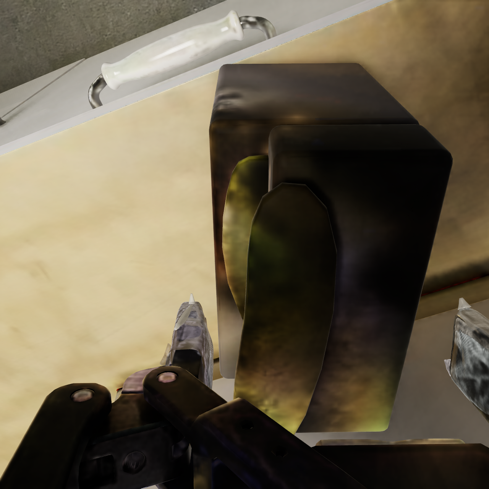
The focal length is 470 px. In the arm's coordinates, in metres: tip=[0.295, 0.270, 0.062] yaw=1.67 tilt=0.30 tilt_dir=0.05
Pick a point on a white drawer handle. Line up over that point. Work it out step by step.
White drawer handle: at (191, 40)
Spot straight below the gripper: (317, 296)
Offset right in the image ≈ -0.061 m
Offset up in the image ≈ 0.064 m
Image right, in the arm's axes = (cos(yaw), sin(yaw)) = (cos(1.67), sin(1.67)) = (-0.099, 0.995)
Image up, in the arm's axes = (-sin(yaw), cos(yaw)) = (-0.995, -0.099)
Move = offset right · image right + offset up · image up = -0.061 · (-0.099, 0.995) + 0.064 · (-0.995, -0.099) = (-0.058, -0.067) m
Target = tip + move = (0.295, 0.270) + (-0.058, -0.067) = (0.237, 0.203) m
Distance to move = √((-0.058)² + (-0.067)²) = 0.089 m
Lined up before the move (within 0.02 m)? 0.089 ≥ 0.02, so no
